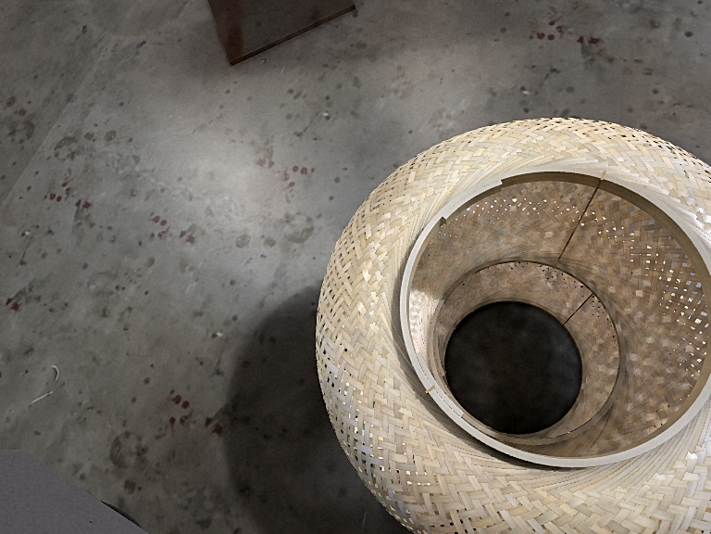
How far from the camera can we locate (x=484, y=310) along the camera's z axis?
0.82 meters

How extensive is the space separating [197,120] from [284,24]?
291mm

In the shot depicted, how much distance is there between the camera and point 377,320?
1.355ft

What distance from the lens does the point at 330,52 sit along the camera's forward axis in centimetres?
106.2

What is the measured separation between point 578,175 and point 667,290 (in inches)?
9.71

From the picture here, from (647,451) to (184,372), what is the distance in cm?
75.7

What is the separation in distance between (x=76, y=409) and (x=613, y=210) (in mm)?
949

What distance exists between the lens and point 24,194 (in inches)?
43.68

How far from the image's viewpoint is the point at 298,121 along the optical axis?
1.02m

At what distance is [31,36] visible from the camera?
1.28 m

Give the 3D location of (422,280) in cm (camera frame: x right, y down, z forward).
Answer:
(8.6, 1.7, 62.6)

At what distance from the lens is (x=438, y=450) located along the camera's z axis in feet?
1.23

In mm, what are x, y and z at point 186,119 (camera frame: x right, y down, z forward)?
(-375, -327, 1084)

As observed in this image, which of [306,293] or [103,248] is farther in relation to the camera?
[103,248]

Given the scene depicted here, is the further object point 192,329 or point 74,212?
point 74,212

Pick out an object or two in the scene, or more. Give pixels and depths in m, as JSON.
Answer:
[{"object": "natural bamboo basket", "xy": [607, 472], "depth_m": 0.343}]

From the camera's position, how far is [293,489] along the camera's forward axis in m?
0.79

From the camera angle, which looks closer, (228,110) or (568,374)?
(568,374)
